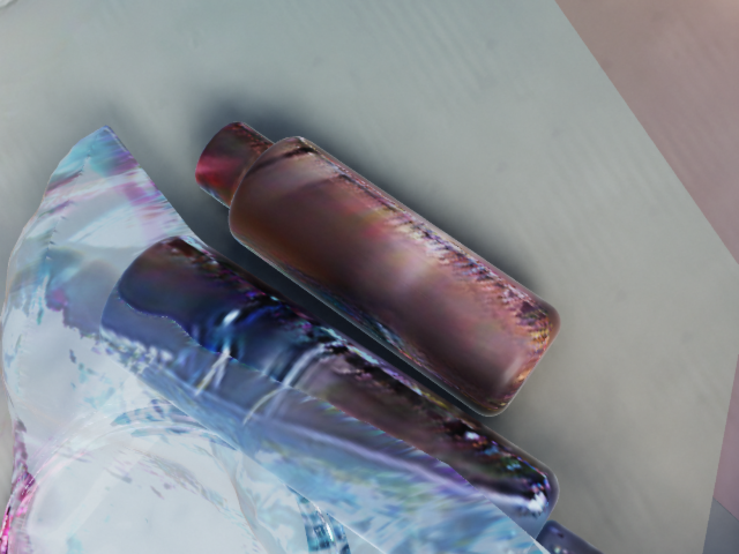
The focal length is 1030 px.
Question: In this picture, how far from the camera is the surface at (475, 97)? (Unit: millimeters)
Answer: 509 millimetres

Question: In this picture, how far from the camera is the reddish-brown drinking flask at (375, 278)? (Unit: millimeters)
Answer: 448 millimetres

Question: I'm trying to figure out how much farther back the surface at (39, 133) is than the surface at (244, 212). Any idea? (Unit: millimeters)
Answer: 82 millimetres

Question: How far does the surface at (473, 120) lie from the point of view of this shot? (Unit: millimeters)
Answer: 508 millimetres

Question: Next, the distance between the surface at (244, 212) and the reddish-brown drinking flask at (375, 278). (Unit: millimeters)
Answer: 69 millimetres

